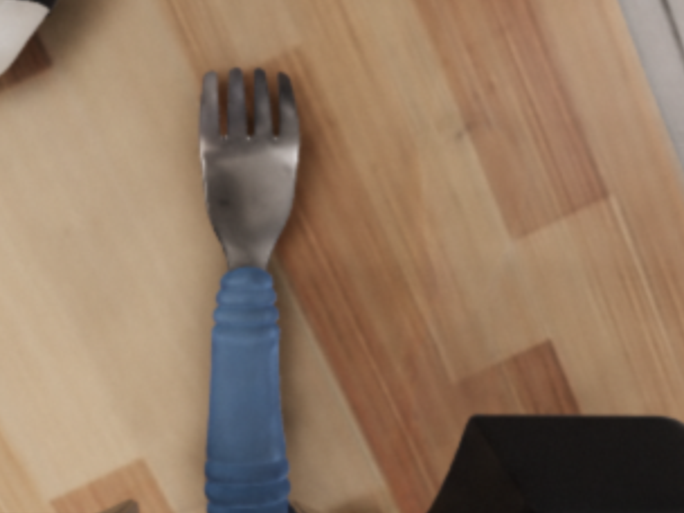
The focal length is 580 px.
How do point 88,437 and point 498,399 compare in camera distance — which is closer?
point 88,437

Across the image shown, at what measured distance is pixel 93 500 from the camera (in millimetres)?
162

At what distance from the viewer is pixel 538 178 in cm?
16.9

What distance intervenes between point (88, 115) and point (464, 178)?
10.2 centimetres

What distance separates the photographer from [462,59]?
6.20 inches

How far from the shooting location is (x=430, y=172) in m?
0.16

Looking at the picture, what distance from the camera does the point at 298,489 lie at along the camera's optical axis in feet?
0.57

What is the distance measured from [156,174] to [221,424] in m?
0.07

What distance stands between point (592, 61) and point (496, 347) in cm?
8.2

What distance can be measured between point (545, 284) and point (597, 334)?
0.02 metres

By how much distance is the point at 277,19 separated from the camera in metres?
0.14

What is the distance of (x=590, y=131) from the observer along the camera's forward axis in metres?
0.17

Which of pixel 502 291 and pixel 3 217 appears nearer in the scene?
pixel 3 217

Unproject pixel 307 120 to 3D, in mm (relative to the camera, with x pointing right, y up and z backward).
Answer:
(-10, 36, -152)

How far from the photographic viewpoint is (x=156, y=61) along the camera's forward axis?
0.461 feet

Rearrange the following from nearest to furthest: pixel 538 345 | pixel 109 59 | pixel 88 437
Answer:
pixel 109 59, pixel 88 437, pixel 538 345

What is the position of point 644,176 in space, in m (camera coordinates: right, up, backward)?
(0.080, 0.023, -0.175)
